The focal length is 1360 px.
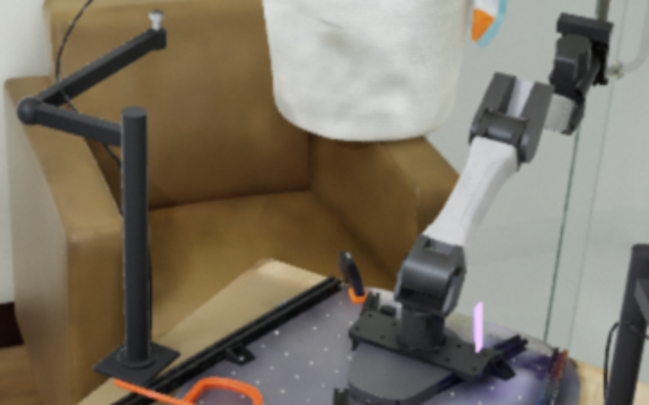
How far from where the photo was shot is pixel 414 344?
1.90 metres

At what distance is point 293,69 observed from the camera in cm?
270.7

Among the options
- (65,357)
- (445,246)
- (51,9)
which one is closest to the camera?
(445,246)

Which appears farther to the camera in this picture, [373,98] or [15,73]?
[15,73]

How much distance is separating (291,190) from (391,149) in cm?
44.9

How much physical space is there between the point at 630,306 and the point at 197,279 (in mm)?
1228

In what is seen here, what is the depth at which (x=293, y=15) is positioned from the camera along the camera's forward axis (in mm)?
2629

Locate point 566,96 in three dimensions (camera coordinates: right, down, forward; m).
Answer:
(0.400, -0.175, 2.254)

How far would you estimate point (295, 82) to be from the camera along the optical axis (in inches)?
107.01

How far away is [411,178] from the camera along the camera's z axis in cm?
258.7

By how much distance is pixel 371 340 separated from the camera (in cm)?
192.5

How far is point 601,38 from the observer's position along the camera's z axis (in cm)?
226.3

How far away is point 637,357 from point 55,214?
1.19 metres

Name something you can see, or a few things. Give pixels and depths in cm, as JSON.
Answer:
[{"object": "white laundry basket", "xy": [402, 67], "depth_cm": 261.8}]

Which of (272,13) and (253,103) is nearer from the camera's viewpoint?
(272,13)

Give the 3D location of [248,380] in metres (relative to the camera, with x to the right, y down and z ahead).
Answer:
(-0.105, 0.245, 1.880)

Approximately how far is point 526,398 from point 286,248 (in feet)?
3.27

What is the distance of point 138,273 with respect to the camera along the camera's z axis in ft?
6.03
